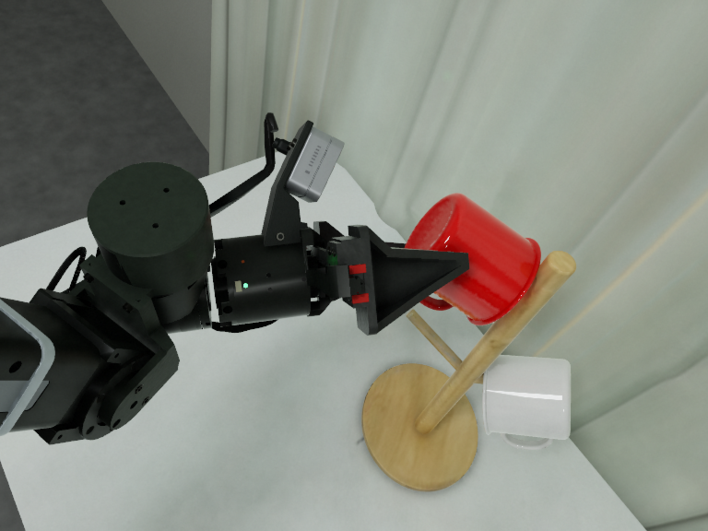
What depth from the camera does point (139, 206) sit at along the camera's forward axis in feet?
0.980

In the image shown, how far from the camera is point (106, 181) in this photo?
305mm

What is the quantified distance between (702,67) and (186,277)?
37.5cm

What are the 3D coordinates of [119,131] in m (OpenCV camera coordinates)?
(-0.725, -0.415, 1.770)

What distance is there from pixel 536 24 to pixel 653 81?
0.113 metres

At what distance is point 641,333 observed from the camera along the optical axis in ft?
1.772

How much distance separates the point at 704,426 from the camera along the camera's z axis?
1.725ft

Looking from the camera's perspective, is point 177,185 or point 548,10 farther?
point 548,10

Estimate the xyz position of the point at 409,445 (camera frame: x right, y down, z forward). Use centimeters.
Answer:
(5.7, 18.6, 61.2)

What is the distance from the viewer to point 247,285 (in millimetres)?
354

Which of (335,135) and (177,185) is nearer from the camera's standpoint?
(177,185)

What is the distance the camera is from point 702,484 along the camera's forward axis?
1.816 ft

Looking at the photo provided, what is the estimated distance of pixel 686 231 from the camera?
473mm

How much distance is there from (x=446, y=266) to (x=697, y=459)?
35.3cm

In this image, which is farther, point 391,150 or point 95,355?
point 391,150

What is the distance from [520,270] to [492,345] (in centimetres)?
9.1

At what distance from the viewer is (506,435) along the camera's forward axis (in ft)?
1.793
